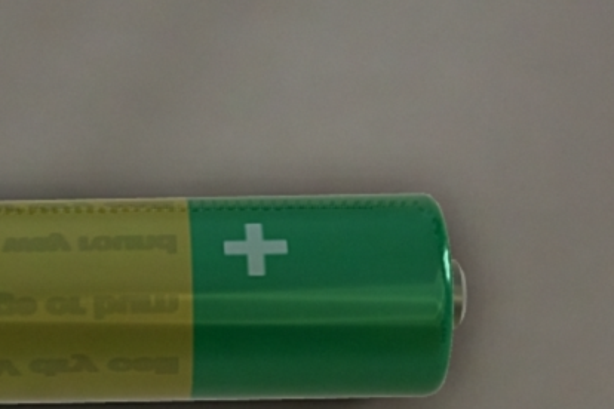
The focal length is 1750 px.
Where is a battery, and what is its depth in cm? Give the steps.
Location: (301, 273)
Edge pixels: (77, 200), (80, 401)
Apparent span = sqrt((80 - 77)**2 + (401 - 200)**2) = 201 px
Physical span ~ 1.3 cm
Distance from the camera = focal length * physical span / apparent span = 1750 * 1.3 / 201 = 11.3 cm
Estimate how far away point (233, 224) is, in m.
0.113
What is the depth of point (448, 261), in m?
0.111
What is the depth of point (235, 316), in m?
0.111
